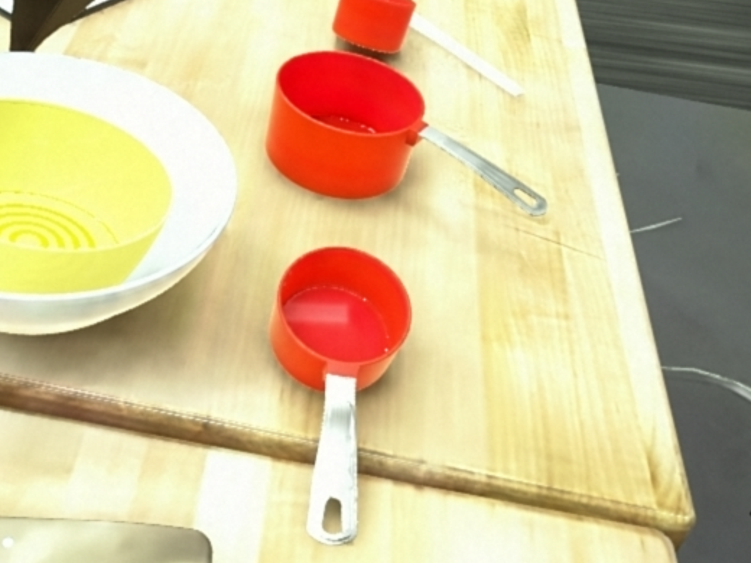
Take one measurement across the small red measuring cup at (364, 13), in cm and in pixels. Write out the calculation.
Actual size ≈ 5.1 cm
Endpoints: (337, 5), (408, 26)
Size in the image = sqrt((408 - 337)^2 + (26 - 5)^2) = 74 px
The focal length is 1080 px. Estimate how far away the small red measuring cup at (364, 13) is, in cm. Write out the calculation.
Depth = focal length * actual size / size in the image = 1080 * 5.1 / 74 = 74.4 cm
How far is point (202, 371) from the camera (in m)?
0.493
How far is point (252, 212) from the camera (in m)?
0.591
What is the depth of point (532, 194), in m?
0.589
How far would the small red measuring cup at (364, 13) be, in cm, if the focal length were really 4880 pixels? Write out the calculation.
Depth = focal length * actual size / size in the image = 4880 * 5.1 / 74 = 336.3 cm
